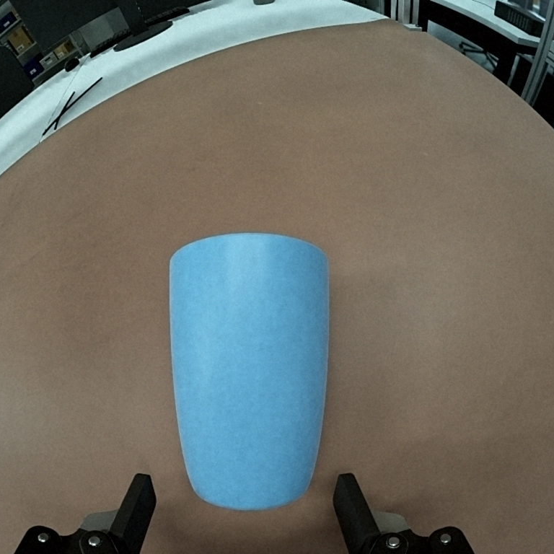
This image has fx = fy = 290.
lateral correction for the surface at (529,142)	Right
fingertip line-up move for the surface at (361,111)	Right by 11.6 cm, up by 24.7 cm
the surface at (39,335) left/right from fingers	Left by 19.0 cm
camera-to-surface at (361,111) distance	23.6 cm
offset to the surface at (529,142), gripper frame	Right by 31.7 cm, up by 23.7 cm, forward by 9.1 cm
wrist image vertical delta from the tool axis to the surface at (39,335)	Up by 3.1 cm
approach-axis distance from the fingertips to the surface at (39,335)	10.2 cm
